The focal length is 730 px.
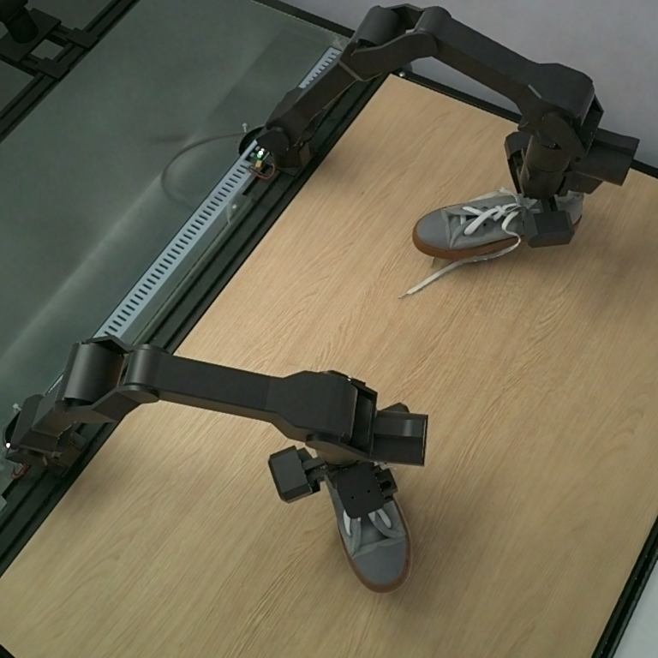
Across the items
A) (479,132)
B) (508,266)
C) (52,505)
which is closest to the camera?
(52,505)

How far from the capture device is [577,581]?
0.94m

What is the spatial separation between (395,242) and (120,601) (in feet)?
2.20

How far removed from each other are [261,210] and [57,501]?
560 mm

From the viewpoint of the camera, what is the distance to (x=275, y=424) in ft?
2.47

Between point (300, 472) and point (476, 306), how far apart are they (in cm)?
41.1

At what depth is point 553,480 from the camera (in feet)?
3.29

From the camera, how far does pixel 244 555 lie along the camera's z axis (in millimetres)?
1001

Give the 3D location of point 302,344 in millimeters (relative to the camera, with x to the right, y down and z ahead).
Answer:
(-40, 24, 1130)

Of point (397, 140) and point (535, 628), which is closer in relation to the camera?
point (535, 628)

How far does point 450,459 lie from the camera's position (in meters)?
1.03

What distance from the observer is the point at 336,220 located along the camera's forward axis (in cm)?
122.3

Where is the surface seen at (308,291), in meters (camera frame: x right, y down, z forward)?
(-0.033, -0.059, 1.170)

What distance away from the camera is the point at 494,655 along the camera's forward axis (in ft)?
3.01

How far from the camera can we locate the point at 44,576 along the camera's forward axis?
1016 millimetres

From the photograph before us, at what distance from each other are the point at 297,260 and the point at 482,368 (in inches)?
13.57

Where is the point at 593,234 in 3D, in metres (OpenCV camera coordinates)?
(0.418, -0.150, 1.163)

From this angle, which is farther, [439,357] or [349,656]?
[439,357]

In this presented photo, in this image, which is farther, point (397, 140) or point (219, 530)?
point (397, 140)

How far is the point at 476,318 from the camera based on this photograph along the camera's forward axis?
112.0cm

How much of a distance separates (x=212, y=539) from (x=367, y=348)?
0.35 meters

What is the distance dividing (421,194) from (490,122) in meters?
0.19

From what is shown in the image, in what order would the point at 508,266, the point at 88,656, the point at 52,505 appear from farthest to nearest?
1. the point at 508,266
2. the point at 52,505
3. the point at 88,656
